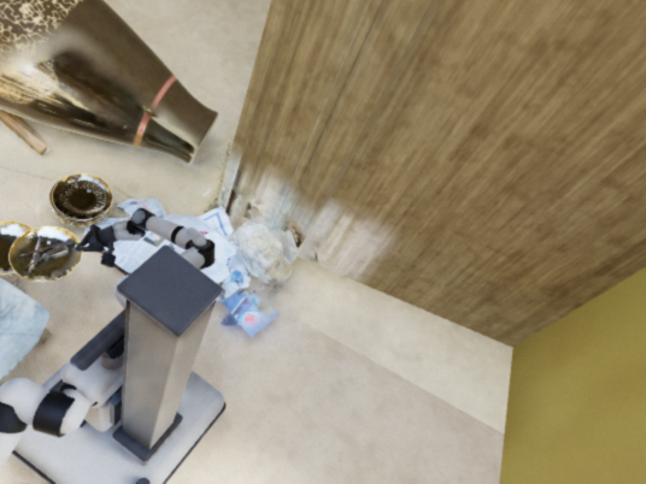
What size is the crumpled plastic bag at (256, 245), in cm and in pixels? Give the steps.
Actual size: about 28.7 cm
Edge pixels: (241, 225), (282, 281)
Size in pixels = sqrt((282 - 241)^2 + (281 - 225)^2) = 69 px
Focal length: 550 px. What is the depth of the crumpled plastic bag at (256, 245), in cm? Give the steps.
Distance from the camera = focal length * actual size / size in pixels = 550 * 28.7 / 69 = 228.8 cm
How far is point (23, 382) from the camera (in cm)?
128.8
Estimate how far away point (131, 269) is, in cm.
210.1
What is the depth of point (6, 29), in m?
1.924
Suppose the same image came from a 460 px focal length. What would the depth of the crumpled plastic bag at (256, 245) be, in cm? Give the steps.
Distance from the camera = focal length * actual size / size in pixels = 460 * 28.7 / 69 = 191.3 cm
